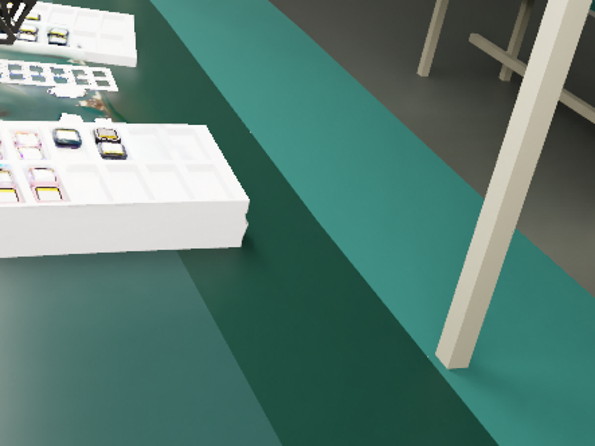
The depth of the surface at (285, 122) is 1.87 metres.
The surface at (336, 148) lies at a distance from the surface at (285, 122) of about 0.12 metres.
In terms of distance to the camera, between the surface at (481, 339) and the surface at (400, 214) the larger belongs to the surface at (400, 214).
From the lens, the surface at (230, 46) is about 2.22 metres away.
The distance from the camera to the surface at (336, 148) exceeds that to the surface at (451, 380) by 0.58 metres.
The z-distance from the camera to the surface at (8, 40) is 1.58 metres.
